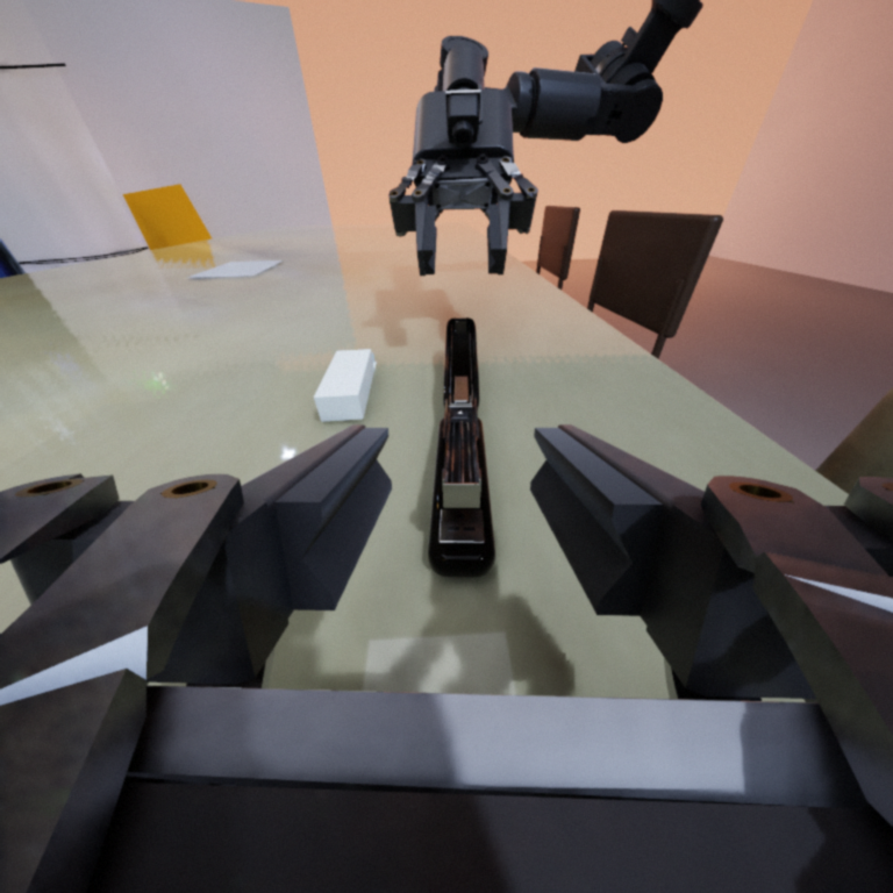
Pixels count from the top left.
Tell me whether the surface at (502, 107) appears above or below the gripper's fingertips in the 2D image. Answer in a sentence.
The surface at (502, 107) appears above the gripper's fingertips in the 2D image.

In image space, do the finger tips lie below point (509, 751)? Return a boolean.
False.

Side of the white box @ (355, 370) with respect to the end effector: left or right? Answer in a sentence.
To line up with the white box @ (355, 370), the gripper must shift left.

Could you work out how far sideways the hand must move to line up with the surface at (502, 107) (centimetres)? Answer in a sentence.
The sideways correction needed to align the end effector with the surface at (502, 107) is 4.0 centimetres to the right.

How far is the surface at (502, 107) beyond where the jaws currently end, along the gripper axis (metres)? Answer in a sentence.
The approach-axis offset between the TCP and the surface at (502, 107) is 0.280 metres.

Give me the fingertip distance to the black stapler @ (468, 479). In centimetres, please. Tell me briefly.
The black stapler @ (468, 479) lies roughly 3.3 centimetres from the fingertips.

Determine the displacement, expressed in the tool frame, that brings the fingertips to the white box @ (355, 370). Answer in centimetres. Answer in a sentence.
It's 7.9 centimetres to the left, 2.1 centimetres up and 14.4 centimetres forward.

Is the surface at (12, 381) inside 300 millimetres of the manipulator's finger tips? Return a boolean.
False

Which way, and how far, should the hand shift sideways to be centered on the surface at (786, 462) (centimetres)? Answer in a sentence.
Measured sideways from the fingers, the position of the surface at (786, 462) is 18.7 centimetres to the right.

